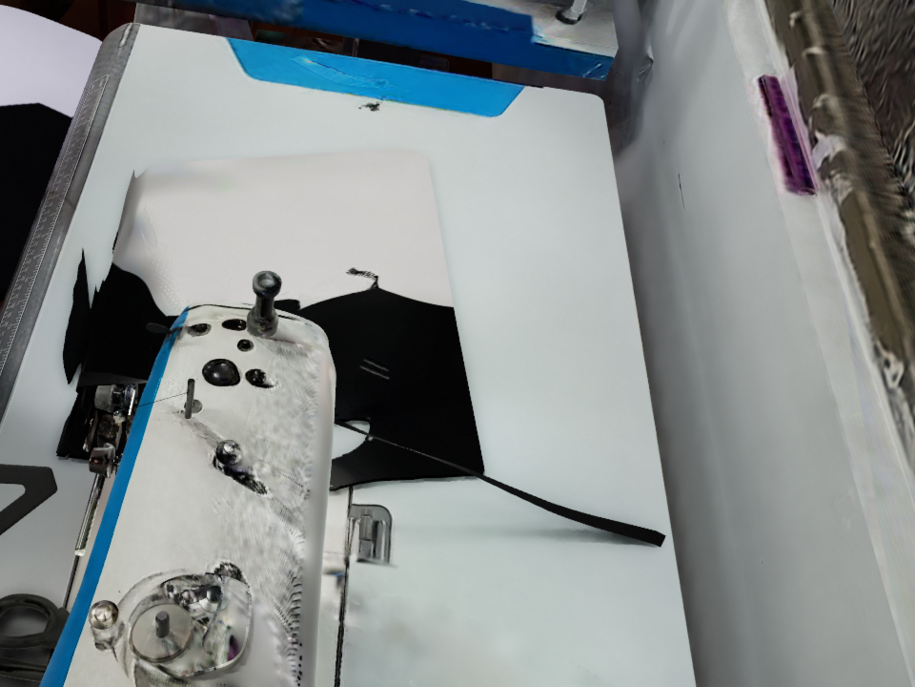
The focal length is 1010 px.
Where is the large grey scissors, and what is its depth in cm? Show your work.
Pixel: (46, 640)
Edge pixels: (25, 593), (25, 648)
Size in the image = 648 - 593 = 55 px
Actual size: about 3.5 cm
Distance from the camera = focal length * actual size / size in the image = 1010 * 3.5 / 55 = 64.3 cm
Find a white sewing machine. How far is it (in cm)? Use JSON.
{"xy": [220, 477], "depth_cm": 46.7}
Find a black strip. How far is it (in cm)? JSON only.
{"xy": [631, 531], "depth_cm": 73.3}
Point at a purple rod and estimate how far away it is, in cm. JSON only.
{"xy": [794, 163], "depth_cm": 83.0}
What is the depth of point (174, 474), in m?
0.47
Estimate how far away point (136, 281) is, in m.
0.82
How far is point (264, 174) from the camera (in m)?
0.93
